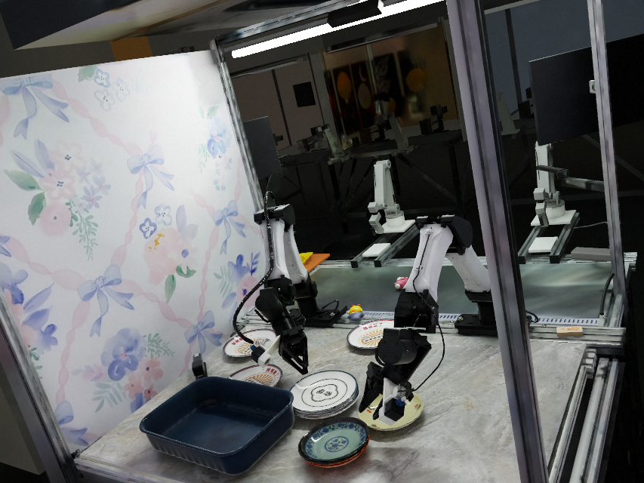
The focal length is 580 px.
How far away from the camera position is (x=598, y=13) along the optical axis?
141.6 cm

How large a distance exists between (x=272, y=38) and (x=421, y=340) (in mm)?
1190

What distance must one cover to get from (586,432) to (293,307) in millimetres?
1124

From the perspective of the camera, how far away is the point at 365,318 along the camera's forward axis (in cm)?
187.1

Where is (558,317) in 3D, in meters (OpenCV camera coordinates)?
(0.647, 0.208, 1.590)

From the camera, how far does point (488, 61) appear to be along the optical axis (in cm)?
62.7

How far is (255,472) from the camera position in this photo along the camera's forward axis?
1.256 m

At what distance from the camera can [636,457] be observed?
1.785 meters

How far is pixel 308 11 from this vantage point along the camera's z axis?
5.940 ft

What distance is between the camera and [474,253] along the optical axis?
1444 mm

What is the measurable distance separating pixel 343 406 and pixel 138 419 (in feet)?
1.976

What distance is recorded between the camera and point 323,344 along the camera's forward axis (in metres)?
1.765

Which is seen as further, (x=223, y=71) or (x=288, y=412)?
(x=223, y=71)

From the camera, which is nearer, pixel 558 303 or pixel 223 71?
pixel 558 303

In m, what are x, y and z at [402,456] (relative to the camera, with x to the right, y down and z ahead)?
(0.166, 0.442, 1.195)

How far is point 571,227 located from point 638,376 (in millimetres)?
560
